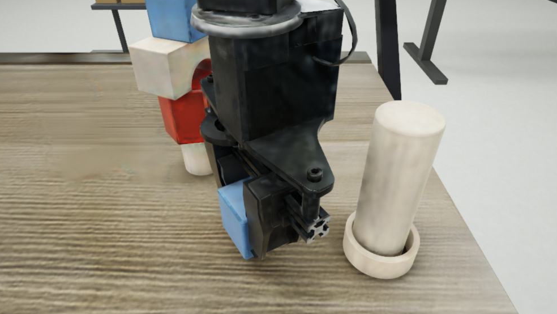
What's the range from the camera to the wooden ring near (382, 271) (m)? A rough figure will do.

0.18 metres.

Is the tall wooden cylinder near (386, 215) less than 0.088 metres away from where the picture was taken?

Nope.

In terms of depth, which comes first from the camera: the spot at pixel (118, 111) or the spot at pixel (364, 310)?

The spot at pixel (364, 310).

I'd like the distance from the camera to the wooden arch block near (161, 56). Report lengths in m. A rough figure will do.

0.19 metres.

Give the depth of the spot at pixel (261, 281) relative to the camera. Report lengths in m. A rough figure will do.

0.18 metres.

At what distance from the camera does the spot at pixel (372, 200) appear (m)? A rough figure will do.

0.17 metres.

